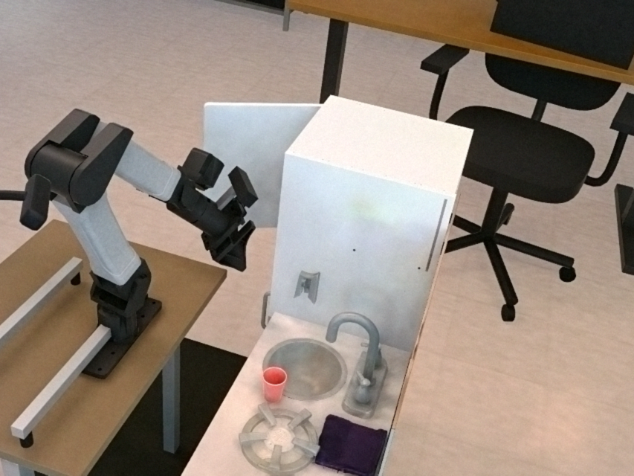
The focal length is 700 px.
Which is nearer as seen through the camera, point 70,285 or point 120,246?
point 120,246

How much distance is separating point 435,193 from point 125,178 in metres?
0.512

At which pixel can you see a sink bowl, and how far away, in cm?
(319, 372), 139.3 cm

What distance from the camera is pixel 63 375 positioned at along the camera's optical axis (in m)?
1.071

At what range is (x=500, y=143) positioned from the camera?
2264 millimetres

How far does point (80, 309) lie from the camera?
1.262 meters

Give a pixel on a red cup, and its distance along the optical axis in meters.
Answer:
(276,383), 1.272 meters

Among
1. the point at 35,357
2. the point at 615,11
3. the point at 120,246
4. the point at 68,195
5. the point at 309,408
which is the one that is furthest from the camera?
the point at 615,11

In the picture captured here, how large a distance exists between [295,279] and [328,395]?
24.3 centimetres

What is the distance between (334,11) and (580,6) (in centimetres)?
80.0

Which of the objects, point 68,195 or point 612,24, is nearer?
point 68,195

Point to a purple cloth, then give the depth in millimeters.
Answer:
(340, 451), 1181 millimeters

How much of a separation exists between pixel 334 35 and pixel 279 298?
1.634m

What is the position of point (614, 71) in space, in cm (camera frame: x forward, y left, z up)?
(220.0, -94.1, 52.6)

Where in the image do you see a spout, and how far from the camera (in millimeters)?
(334,329), 1254 millimeters

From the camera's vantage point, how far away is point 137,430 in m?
1.779

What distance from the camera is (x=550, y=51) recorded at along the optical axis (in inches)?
89.98

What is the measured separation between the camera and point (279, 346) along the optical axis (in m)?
1.376

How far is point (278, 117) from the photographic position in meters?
1.455

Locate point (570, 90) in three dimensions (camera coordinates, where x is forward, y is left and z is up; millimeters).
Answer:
(2326, -848, 493)

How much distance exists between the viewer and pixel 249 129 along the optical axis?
145.7 cm
